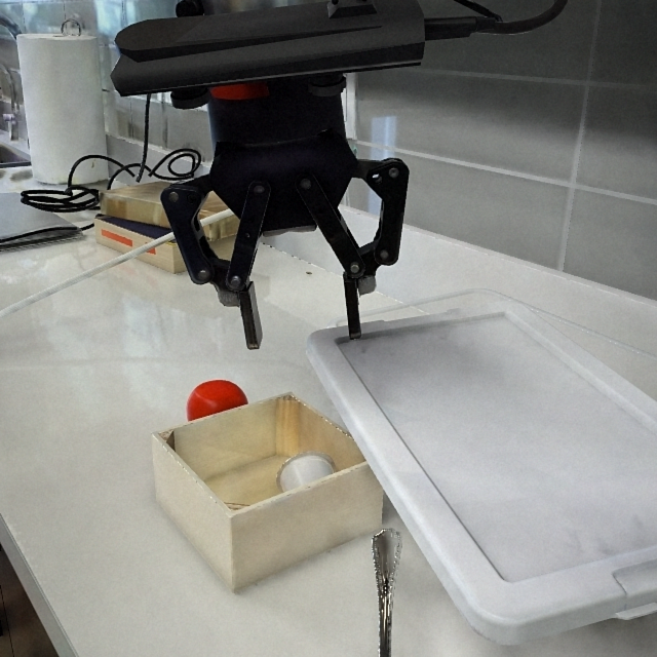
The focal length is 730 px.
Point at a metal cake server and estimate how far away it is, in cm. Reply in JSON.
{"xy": [383, 562], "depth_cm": 46.0}
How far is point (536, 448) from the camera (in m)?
0.460
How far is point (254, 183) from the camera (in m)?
0.403
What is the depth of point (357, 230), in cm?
109.7
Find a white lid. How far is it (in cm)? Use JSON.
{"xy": [541, 522], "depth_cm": 39.7}
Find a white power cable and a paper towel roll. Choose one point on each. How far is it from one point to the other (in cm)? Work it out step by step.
White power cable: at (93, 270), depth: about 94.9 cm
Paper towel roll: at (55, 97), depth: about 168.6 cm
Gap in the image plane: about 56.2 cm
Depth gap = 168.6 - 94.9 = 73.7 cm
Total distance = sqrt(gap in the image plane^2 + depth gap^2) = sqrt(56.2^2 + 73.7^2) = 92.7 cm
